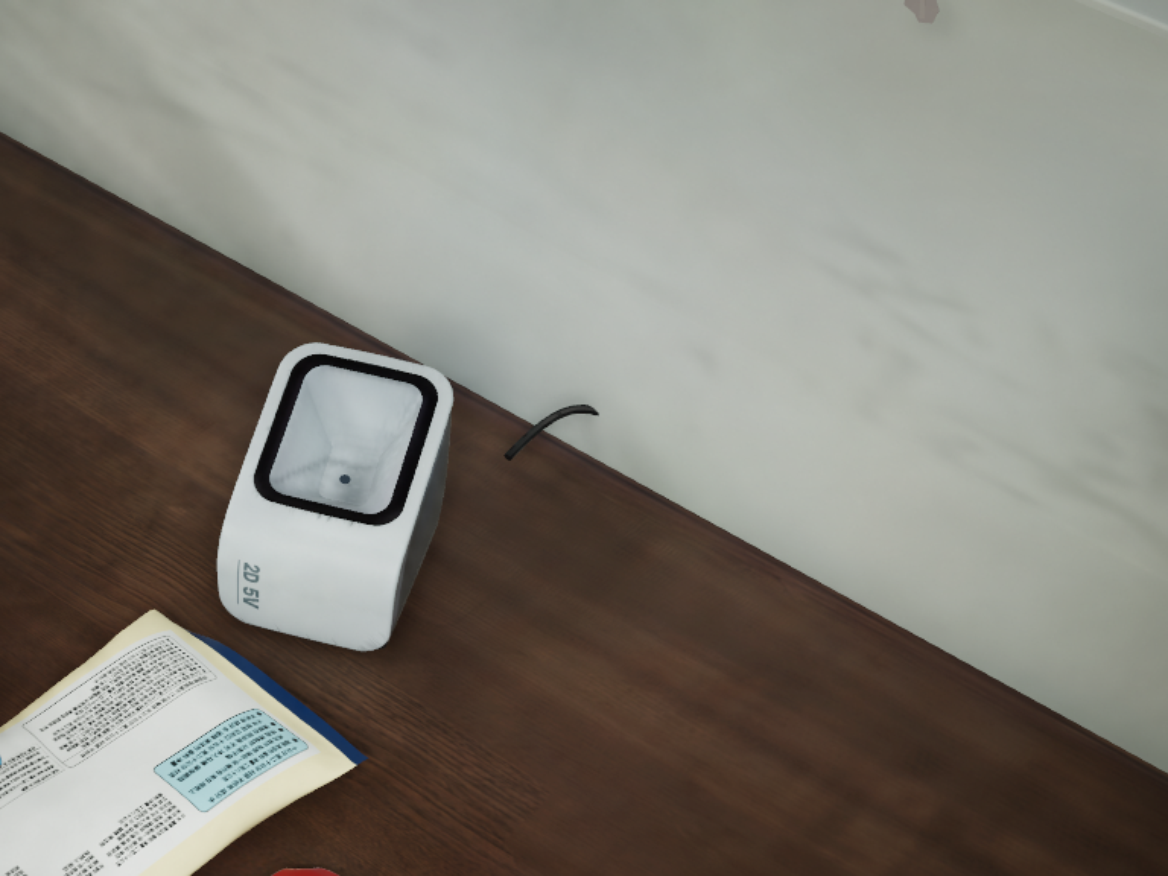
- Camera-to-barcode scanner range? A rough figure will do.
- That's 1.2 metres.
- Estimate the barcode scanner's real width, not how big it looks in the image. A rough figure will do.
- 0.1 metres, roughly.
